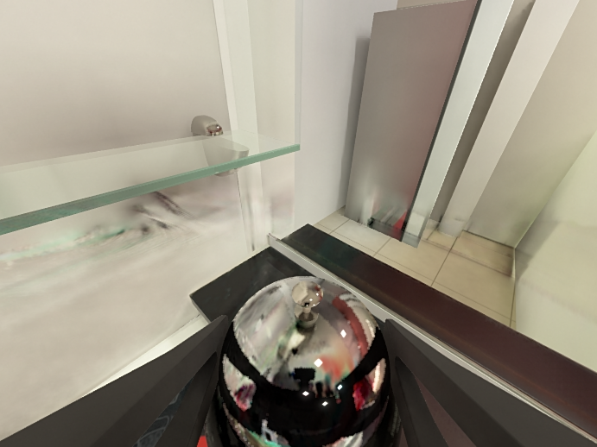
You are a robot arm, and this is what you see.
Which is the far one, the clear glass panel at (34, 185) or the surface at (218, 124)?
The surface at (218, 124).
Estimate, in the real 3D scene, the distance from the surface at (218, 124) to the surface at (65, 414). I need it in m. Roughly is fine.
0.24 m.
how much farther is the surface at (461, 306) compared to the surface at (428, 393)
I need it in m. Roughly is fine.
0.09 m.
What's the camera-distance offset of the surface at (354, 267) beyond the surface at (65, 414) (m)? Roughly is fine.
0.33 m.
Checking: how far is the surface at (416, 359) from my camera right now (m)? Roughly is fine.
0.07 m.
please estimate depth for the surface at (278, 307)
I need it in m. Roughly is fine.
0.09 m.
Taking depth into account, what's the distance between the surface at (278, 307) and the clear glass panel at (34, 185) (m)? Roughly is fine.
0.17 m.
